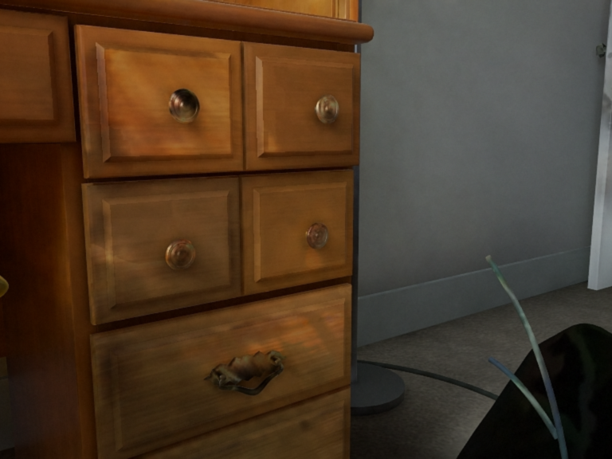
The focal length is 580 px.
Operator: What depth would a depth sensor at the camera report for the desk drawer seen at (150, 91)?
[A] 1.106 m [B] 0.568 m
Robot: B
Operator: Find the depth of the spot at pixel (147, 227).
[A] 1.142 m [B] 0.597 m [C] 2.186 m [D] 4.183 m
Robot: B
Operator: Give me the depth of the spot at pixel (420, 445).
[A] 2.396 m [B] 1.101 m
Robot: B
Operator: Tell me how far into the scene the spot at pixel (409, 397) sits, measured from the camera.
[A] 0.895 m [B] 1.299 m
Robot: B
Operator: Estimate how far from the lens the spot at pixel (129, 110) is.
[A] 0.335 m [B] 0.559 m
Robot: B
Operator: Depth to the spot at pixel (278, 295), please.
[A] 0.181 m [B] 0.365 m [C] 0.738 m [D] 0.089 m
Robot: C
Operator: Who's closer to the camera, the spot at pixel (325, 431) or the spot at pixel (398, 332)?
[A] the spot at pixel (325, 431) [B] the spot at pixel (398, 332)
Robot: A
